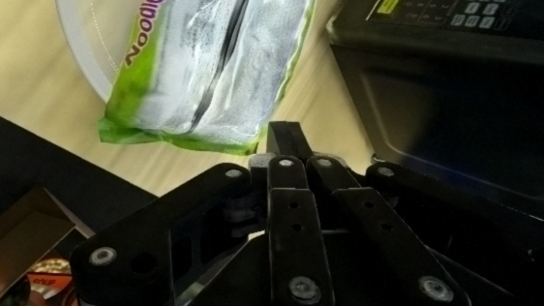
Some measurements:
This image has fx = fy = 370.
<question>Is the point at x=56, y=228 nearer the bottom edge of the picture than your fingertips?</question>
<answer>yes</answer>
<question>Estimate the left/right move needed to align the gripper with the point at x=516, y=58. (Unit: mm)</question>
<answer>200 mm to the right</answer>
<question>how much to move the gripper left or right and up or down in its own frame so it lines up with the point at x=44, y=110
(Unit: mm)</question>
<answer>142 mm to the left, 12 mm down</answer>
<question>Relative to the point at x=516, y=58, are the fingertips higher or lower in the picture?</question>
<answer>lower</answer>
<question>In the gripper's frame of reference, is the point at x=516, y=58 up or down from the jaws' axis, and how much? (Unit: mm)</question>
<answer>8 mm up</answer>
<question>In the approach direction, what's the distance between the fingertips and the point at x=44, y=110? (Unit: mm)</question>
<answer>75 mm</answer>
